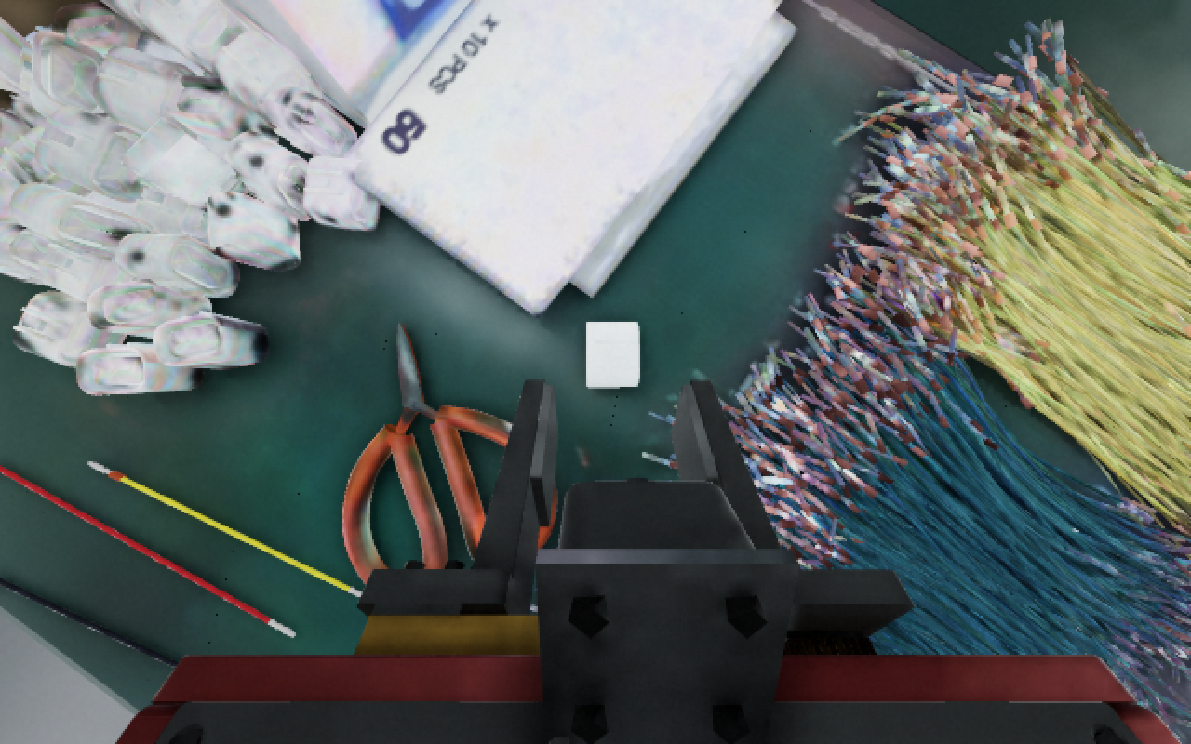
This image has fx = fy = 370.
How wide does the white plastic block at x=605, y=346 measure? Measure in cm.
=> Around 2.3cm.
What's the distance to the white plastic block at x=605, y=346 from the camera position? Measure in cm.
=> Around 15.8cm.
